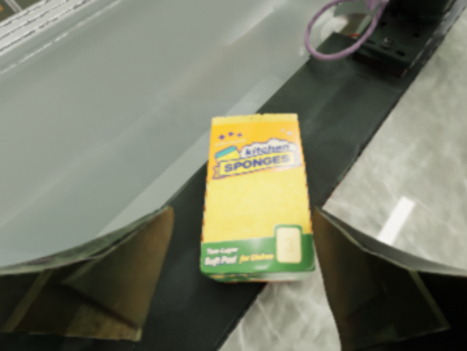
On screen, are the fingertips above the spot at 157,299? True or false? True.
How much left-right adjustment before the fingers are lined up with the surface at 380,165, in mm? 133mm right.
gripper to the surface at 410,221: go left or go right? Going by the photo, right.
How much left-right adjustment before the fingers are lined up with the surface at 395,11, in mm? 179mm right, more or less.
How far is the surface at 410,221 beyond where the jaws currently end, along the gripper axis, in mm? Still 33mm.
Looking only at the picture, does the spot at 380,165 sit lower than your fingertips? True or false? False.
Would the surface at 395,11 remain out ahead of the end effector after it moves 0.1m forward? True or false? True
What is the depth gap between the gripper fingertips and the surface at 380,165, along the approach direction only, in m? 0.090m more.
